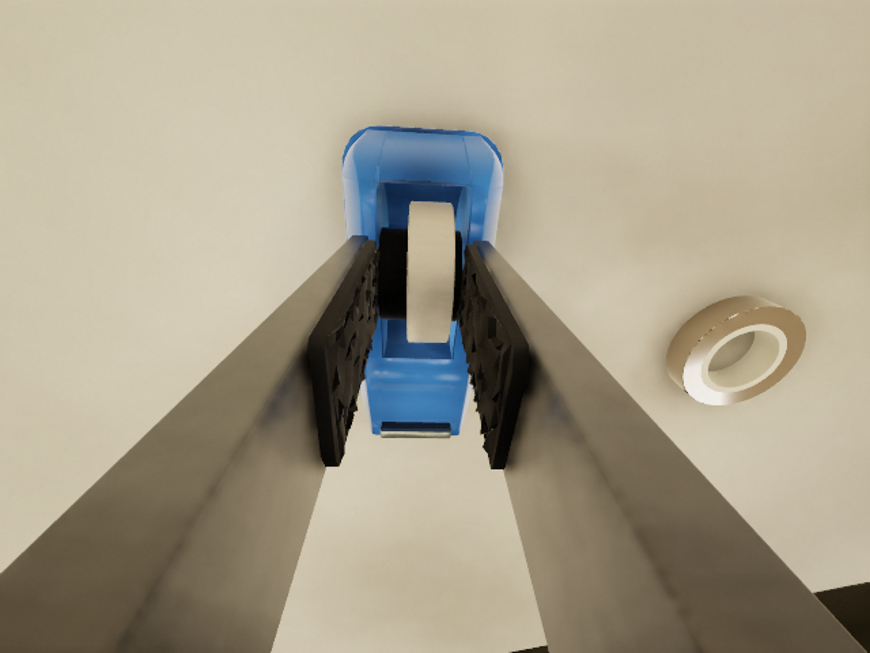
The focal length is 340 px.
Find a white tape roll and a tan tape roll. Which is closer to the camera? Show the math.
White tape roll: pixel (423, 282), depth ≈ 8.3 cm
Tan tape roll: pixel (688, 357), depth ≈ 14.9 cm
Comparison: 8.3 < 14.9
Closer: white tape roll
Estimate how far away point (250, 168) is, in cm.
12.0
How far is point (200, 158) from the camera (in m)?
0.118
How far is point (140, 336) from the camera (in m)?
0.149
